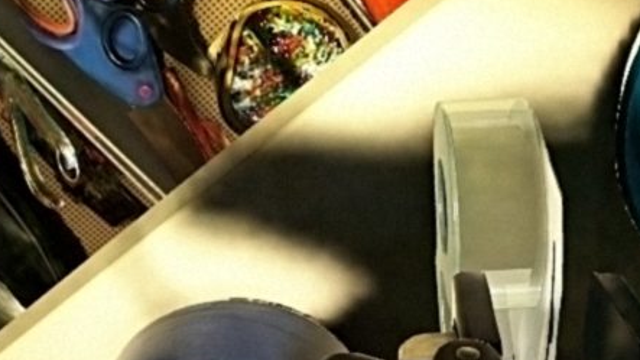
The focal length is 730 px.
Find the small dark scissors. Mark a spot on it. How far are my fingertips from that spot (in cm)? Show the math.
Where the fingertips would meet: pixel (531, 310), depth ≈ 17.0 cm
Small dark scissors: pixel (159, 19), depth ≈ 38.3 cm
Forward = object depth - fingertip depth = 38.3 - 17.0 = 21.3 cm
Right of the fingertips ≈ -15.6 cm
Down from the fingertips ≈ -12.4 cm
Total distance = sqrt(forward^2 + right^2 + down^2) = sqrt(21.3^2 + (-15.6)^2 + (-12.4)^2) = 29.2 cm
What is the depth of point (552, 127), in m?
0.237
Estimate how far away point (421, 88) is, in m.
0.229
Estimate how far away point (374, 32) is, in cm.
24.5
